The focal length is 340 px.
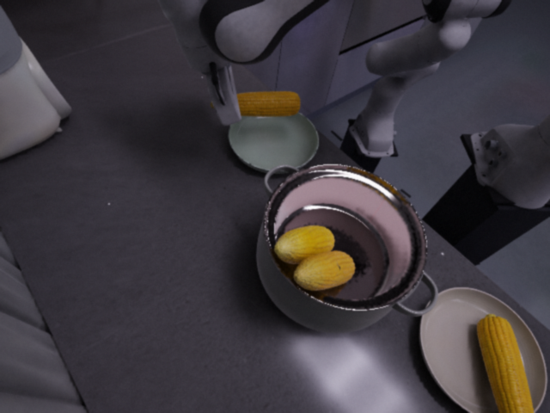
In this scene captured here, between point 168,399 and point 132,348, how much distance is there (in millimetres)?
91

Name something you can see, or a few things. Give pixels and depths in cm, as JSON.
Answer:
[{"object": "corn", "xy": [310, 242], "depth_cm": 44.4}]

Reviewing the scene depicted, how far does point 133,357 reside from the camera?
495mm

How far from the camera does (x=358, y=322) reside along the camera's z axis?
0.47 metres

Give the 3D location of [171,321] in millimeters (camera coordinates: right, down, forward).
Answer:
(-163, 180, 528)

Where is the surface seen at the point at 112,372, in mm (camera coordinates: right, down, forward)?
(-234, 237, 482)

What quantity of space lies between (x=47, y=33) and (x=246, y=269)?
2.787ft

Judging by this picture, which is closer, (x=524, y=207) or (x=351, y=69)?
(x=524, y=207)

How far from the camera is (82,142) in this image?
0.70 m

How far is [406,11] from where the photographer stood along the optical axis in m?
1.79

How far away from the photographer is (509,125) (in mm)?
758

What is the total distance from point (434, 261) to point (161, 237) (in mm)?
508

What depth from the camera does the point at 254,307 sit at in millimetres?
553

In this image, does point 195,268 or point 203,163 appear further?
point 203,163

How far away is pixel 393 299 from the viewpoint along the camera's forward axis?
1.466ft

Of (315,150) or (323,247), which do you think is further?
(315,150)

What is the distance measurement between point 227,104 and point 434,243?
18.50 inches

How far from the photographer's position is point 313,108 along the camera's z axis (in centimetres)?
186.6
